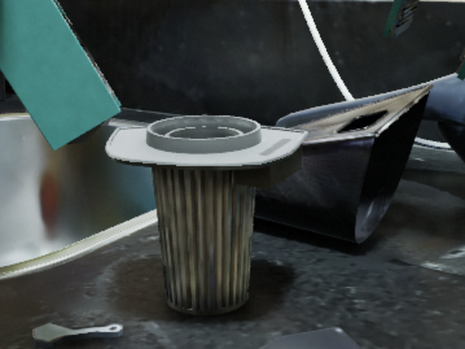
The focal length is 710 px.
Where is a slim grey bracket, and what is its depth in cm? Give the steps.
Location: (42, 339)
Edge pixels: (33, 335), (120, 335)
Size in the image = 120 − 33 = 87 px
Physical size ≈ 4.2 cm
Distance from the camera = focal length × physical size / size in the image = 710 × 4.2 / 87 = 34.3 cm
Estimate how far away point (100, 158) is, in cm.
87.3
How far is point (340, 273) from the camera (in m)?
0.44
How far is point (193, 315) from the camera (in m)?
0.38
